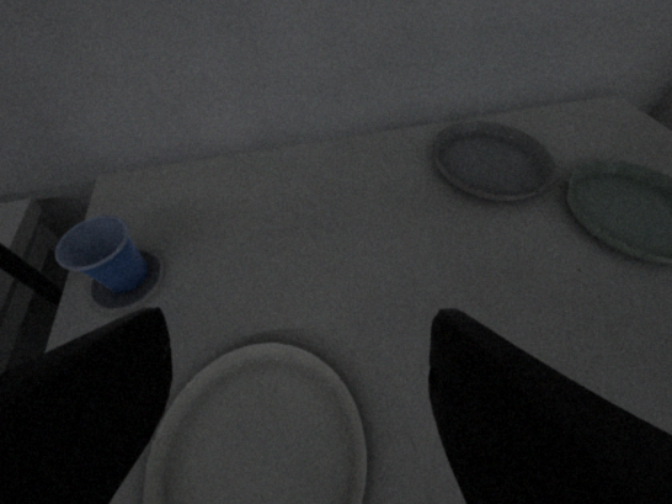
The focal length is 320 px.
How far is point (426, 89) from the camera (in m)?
0.549
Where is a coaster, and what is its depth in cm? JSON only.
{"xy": [145, 290], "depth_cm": 38.9}
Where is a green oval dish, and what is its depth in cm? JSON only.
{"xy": [639, 195], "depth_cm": 48.0}
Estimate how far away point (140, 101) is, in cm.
45.4
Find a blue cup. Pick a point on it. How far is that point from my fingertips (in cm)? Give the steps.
Where the fingertips would meet: at (300, 346), depth ~ 7.5 cm
Blue cup: at (81, 244), depth ~ 36.2 cm
Forward = object depth - fingertip depth = 36.2 - 7.5 = 28.7 cm
Right of the fingertips ~ -27.1 cm
Down from the fingertips ~ -0.8 cm
Straight-line distance = sqrt(forward**2 + right**2 + down**2) = sqrt(28.7**2 + (-27.1)**2 + (-0.8)**2) = 39.5 cm
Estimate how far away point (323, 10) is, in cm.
42.0
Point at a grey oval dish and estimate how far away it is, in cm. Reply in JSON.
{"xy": [492, 173], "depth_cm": 51.2}
